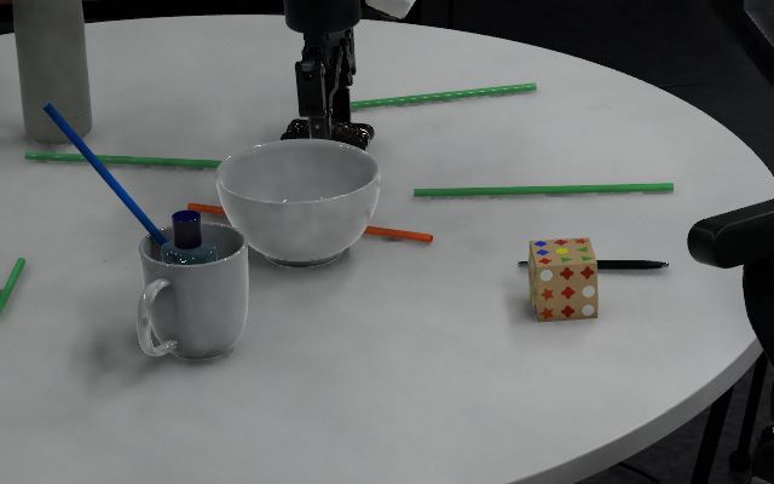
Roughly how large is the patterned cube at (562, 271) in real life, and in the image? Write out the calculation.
Actual size ≈ 7.3 cm
Opposite edges: (561, 239), (565, 320)
Apparent size = √((565 - 561)² + (320 - 239)²) = 81 px
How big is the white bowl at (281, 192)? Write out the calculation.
Actual size ≈ 14.0 cm
Opposite edges: (221, 203), (376, 203)
Apparent size = 376 - 221 = 155 px
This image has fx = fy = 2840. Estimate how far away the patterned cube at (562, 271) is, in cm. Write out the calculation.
Distance from the camera = focal length · actual size / apparent size = 2840 · 7.3 / 81 = 256.0 cm
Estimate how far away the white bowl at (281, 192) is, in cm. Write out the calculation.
Distance from the camera = focal length · actual size / apparent size = 2840 · 14.0 / 155 = 256.5 cm
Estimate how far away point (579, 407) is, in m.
2.32
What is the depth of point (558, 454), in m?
2.25
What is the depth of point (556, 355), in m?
2.41
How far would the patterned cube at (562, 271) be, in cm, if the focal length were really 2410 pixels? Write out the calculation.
Distance from the camera = focal length · actual size / apparent size = 2410 · 7.3 / 81 = 217.2 cm
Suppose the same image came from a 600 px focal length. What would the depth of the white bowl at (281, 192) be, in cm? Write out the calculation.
Distance from the camera = focal length · actual size / apparent size = 600 · 14.0 / 155 = 54.2 cm
